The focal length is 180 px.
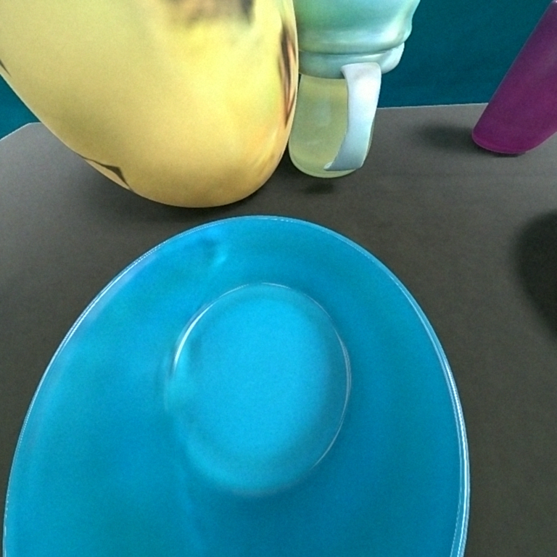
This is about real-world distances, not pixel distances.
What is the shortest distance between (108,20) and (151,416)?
5.60 inches

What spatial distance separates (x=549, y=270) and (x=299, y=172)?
0.19m

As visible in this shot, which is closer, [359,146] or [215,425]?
[215,425]

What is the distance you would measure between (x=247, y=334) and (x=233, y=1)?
0.14m

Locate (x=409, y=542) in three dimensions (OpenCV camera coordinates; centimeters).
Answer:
(2.8, 5.7, 3.8)

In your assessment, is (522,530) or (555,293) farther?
(555,293)

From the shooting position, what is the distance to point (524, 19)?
0.19 m

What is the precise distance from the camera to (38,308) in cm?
11.3

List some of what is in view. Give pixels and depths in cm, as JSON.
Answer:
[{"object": "sippy cup", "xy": [320, 135], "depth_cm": 13.9}]

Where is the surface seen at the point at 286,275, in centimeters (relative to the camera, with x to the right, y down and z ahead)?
(0.4, -0.2, 10.3)

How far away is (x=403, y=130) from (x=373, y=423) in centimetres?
30.3

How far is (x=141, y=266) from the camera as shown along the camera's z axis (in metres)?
0.07

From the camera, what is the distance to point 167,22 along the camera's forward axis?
0.201ft

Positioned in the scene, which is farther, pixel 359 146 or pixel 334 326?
pixel 359 146

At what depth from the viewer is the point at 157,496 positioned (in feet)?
0.18

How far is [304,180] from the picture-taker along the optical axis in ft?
0.56

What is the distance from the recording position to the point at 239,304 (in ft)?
0.35

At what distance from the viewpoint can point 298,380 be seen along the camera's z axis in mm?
85
